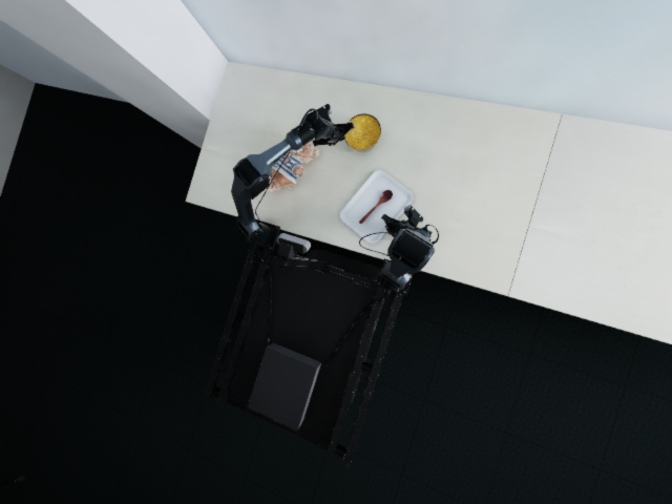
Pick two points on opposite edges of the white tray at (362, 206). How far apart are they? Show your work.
Physical size ≈ 26.8 cm
Edges: (354, 231), (396, 181)
Size in the image = √((396 − 354)² + (231 − 181)²) = 65 px
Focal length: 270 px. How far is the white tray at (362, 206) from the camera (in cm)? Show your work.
Depth = focal length × physical size ÷ size in the image = 270 × 26.8 ÷ 65 = 111.3 cm
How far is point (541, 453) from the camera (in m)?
1.581
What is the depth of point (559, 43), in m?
0.753
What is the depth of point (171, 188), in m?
2.209
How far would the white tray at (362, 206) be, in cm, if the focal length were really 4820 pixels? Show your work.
Depth = focal length × physical size ÷ size in the image = 4820 × 26.8 ÷ 65 = 1987.3 cm
